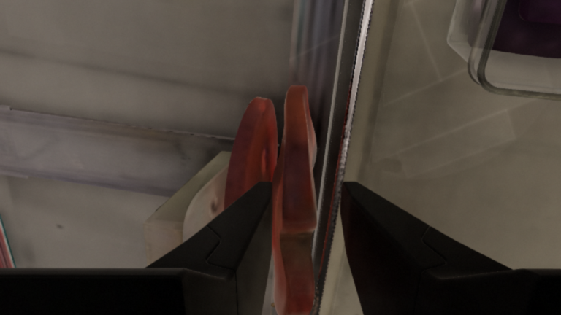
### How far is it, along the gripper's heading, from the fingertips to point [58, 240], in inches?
3.1 inches.

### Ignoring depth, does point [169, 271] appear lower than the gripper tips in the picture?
Yes.

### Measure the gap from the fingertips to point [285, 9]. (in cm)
7.7 centimeters.

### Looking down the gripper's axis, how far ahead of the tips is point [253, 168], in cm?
2.5 centimeters.

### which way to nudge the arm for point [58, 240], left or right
Left.

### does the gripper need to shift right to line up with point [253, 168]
No.

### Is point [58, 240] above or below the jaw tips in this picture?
Below.

